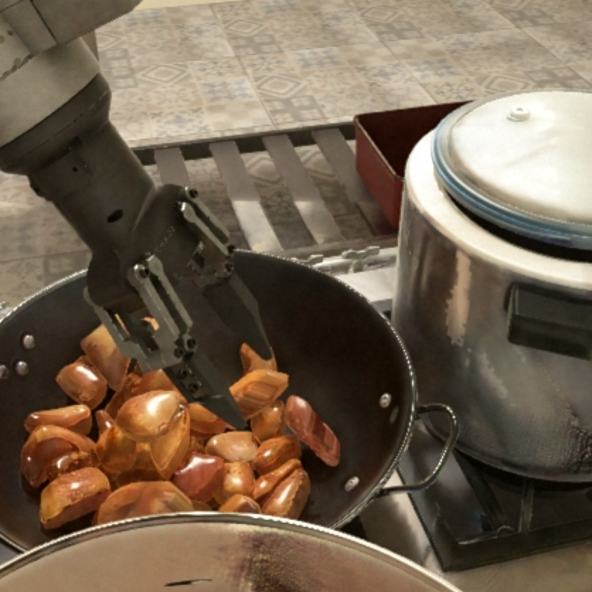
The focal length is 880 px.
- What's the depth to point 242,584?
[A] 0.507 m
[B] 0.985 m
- [A] 0.507 m
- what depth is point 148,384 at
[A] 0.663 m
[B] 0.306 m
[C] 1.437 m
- [A] 0.663 m
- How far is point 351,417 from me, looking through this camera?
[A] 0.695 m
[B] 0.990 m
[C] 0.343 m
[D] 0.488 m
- [A] 0.695 m
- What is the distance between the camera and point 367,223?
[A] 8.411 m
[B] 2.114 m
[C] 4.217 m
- [B] 2.114 m
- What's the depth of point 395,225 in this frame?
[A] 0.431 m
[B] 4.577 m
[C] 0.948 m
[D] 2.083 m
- [D] 2.083 m
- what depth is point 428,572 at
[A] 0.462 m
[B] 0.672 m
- [A] 0.462 m
